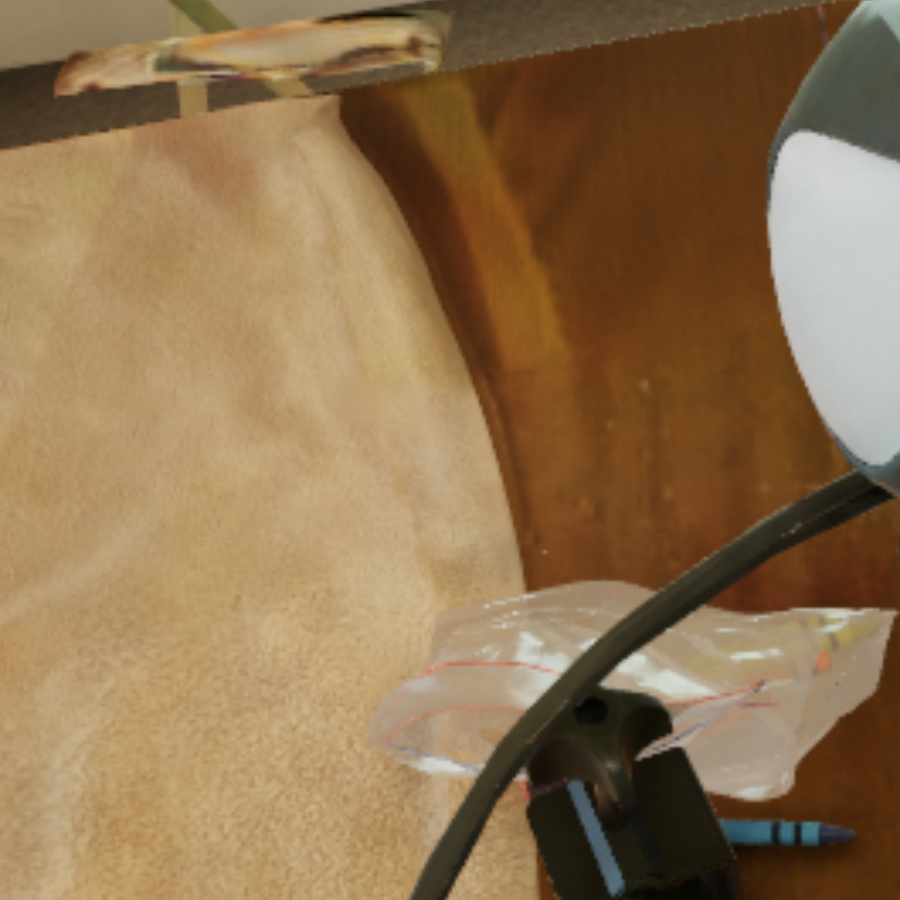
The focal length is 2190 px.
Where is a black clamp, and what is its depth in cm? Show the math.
Pixel: (643, 830)
Opposite edges: (550, 882), (719, 819)
Size in the image = sqrt((719 - 550)^2 + (882 - 819)^2) = 180 px
Actual size ≈ 5.4 cm
Distance from the camera = focal length * actual size / size in the image = 2190 * 5.4 / 180 = 65.7 cm
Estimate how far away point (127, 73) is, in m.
1.134
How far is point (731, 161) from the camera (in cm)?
99.0
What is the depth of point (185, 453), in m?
0.925
